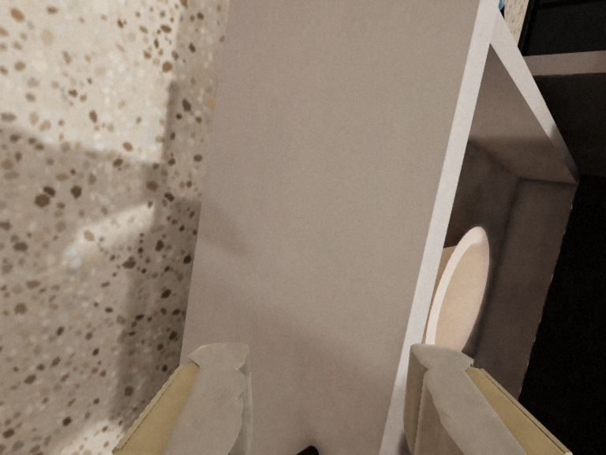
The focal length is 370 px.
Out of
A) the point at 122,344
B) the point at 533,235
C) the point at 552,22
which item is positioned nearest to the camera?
the point at 122,344

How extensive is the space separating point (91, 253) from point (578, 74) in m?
0.40

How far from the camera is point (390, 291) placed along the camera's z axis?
5.50 inches

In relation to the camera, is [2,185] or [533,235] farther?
[533,235]

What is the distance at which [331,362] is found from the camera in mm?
156

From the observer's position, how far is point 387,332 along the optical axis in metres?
0.14

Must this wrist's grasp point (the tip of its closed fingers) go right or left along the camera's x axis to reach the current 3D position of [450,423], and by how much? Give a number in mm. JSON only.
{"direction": "right", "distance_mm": 20}

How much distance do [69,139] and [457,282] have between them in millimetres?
371

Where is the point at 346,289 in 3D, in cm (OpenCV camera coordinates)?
(1.8, 2.6, 15.2)

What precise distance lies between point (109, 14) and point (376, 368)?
0.857 feet

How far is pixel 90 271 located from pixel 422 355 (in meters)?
0.25

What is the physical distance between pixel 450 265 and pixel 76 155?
284 mm

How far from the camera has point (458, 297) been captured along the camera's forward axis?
0.39 m

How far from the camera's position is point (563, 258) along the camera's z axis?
2.405 ft

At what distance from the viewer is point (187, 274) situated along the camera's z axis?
32.0 centimetres

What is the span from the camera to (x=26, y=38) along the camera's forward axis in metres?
0.21

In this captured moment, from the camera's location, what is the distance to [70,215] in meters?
0.24

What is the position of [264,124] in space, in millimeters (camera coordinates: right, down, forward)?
(-20, -53, 187)

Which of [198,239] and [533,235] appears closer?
[198,239]

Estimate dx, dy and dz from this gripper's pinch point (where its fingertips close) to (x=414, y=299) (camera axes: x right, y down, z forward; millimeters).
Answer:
(34, -20, 24)

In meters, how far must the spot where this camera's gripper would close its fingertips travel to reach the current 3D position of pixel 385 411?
0.04

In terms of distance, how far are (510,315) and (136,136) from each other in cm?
58.6

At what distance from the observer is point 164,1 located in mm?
257

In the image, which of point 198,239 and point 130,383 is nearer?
point 198,239

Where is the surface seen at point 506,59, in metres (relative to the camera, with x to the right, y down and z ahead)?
(0.102, -0.084, 0.182)

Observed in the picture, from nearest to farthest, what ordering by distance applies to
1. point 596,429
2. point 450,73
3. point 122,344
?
point 450,73 → point 122,344 → point 596,429

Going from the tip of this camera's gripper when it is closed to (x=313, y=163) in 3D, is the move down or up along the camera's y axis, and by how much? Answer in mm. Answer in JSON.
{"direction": "up", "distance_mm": 76}
